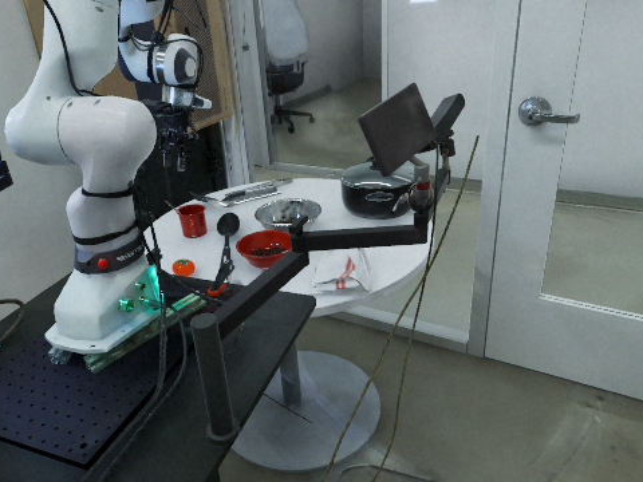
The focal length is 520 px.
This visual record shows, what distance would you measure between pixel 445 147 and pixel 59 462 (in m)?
0.808

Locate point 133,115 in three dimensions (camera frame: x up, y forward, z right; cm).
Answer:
(19.0, 77.6, -28.5)

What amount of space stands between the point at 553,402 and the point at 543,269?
0.478 m

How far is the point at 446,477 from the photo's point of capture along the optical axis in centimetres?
164.7

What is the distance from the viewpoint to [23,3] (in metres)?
2.041

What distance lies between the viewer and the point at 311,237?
82.9 centimetres

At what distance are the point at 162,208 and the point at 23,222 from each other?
2.180 ft

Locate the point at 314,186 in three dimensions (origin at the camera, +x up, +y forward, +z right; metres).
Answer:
(0.200, 1.936, -0.029)

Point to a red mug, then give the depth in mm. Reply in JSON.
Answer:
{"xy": [189, 228], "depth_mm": 1575}

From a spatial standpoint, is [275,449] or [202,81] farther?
[202,81]

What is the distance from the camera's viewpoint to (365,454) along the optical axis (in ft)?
5.688

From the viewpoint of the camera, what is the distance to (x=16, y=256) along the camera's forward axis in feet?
7.205

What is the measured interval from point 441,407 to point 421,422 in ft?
0.349

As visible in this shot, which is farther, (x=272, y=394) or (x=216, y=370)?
(x=272, y=394)

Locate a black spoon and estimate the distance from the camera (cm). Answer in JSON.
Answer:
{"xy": [231, 225], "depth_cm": 162.7}

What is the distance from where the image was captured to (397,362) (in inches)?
84.20

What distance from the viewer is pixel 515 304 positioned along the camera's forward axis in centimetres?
197.2

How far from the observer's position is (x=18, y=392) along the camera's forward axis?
82.0cm
